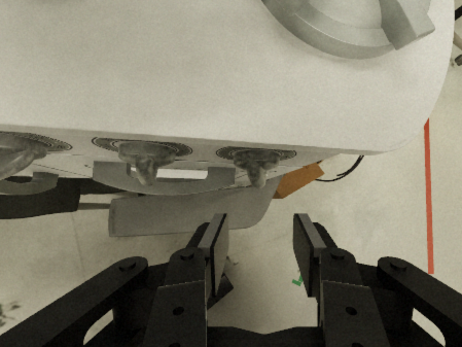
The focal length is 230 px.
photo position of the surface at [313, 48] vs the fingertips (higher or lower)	Higher
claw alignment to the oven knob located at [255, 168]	Left by 0.3 cm, up by 2.8 cm
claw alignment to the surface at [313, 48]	Right by 3.2 cm, up by 10.2 cm
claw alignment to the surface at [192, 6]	Left by 3.7 cm, up by 12.0 cm
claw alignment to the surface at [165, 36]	Left by 4.9 cm, up by 10.2 cm
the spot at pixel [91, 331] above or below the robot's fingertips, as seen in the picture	Below
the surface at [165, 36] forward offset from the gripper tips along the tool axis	1.3 cm
